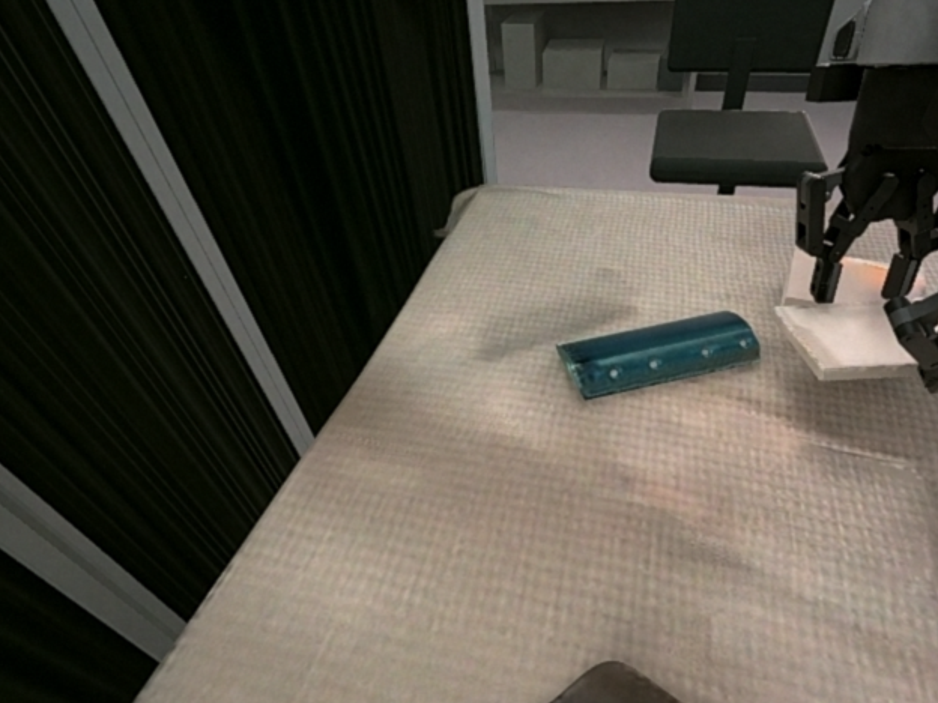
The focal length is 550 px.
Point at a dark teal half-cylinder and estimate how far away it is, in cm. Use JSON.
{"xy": [614, 359], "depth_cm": 48.1}
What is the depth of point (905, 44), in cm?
35.0
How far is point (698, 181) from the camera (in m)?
1.439
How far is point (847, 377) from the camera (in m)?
0.388
